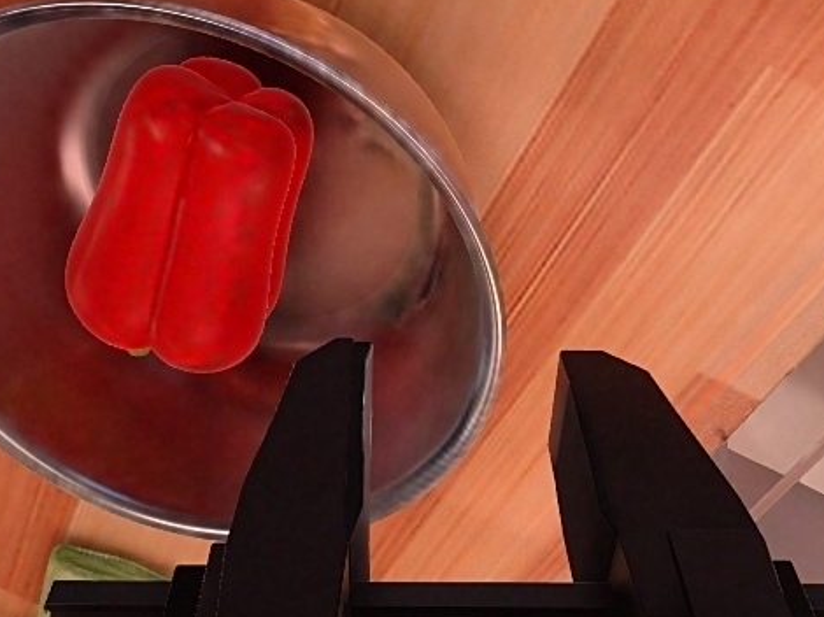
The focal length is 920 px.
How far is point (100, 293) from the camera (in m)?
0.174
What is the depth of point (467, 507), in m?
0.245
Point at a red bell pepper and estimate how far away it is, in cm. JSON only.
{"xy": [213, 163], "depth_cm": 16.1}
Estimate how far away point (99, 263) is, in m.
0.173
